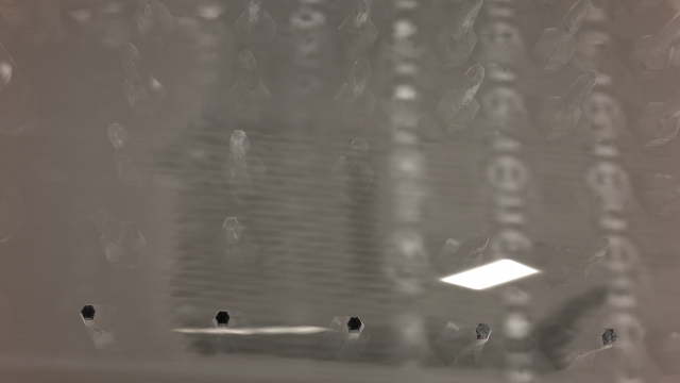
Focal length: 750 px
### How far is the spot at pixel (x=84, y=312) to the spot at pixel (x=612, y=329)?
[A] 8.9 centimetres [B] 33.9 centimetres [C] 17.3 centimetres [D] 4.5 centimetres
[D] 4.5 centimetres

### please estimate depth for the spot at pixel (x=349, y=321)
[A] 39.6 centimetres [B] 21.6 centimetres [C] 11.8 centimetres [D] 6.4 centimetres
[D] 6.4 centimetres

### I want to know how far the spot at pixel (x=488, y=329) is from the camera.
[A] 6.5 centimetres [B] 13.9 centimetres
[A] 6.5 centimetres

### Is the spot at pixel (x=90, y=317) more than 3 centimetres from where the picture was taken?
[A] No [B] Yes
[B] Yes

